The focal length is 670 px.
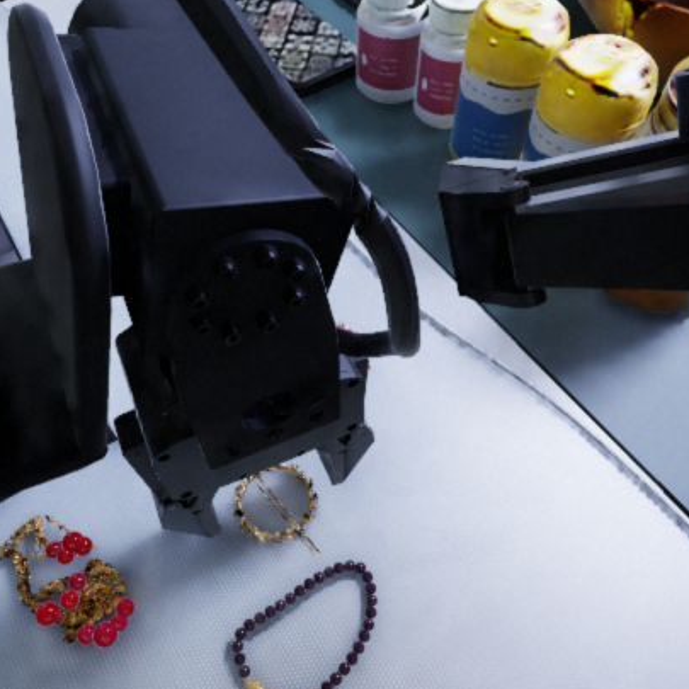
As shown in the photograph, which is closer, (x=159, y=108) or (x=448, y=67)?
(x=159, y=108)

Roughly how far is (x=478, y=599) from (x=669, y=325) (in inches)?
8.35

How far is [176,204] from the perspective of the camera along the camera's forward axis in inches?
4.51

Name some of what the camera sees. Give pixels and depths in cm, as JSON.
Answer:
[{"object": "gold red jewellery", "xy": [79, 606], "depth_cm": 31.8}, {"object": "gold round hair clip", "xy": [284, 535], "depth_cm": 34.3}]

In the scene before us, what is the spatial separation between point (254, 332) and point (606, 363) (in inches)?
12.26

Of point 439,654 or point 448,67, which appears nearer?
point 439,654

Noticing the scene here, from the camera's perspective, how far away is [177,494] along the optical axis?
0.802 feet

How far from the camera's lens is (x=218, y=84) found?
142 mm

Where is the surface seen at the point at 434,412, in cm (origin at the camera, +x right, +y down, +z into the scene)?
(5.1, 3.9, 38.6)

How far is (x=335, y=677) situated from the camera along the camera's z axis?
0.993 ft

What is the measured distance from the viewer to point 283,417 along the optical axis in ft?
0.62

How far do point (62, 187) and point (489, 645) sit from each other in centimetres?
28.9

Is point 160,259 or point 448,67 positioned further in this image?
point 448,67

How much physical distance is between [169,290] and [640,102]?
0.34m

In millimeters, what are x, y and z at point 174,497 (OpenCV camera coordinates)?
(-63, 57, 245)

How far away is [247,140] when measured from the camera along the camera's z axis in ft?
0.43

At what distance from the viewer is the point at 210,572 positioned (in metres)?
0.34

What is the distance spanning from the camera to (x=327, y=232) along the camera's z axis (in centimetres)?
13.6
